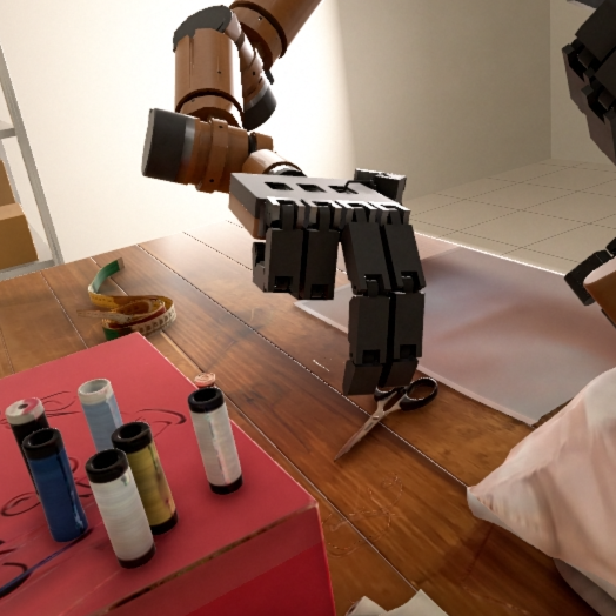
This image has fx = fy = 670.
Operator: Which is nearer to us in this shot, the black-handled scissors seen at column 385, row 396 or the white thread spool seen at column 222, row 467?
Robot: white thread spool
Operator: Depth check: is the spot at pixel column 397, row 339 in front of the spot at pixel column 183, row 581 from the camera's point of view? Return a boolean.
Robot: false
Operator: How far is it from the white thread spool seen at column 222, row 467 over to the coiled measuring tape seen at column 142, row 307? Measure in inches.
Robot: 23.7
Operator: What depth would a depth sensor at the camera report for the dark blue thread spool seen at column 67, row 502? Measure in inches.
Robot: 13.0
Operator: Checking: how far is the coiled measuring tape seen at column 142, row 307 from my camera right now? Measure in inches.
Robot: 36.0
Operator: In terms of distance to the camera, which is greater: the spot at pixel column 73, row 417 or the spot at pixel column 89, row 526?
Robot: spot at pixel column 73, row 417
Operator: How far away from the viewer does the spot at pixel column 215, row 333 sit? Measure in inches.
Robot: 32.5
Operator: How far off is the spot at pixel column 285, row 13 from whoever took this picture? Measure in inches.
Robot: 38.7
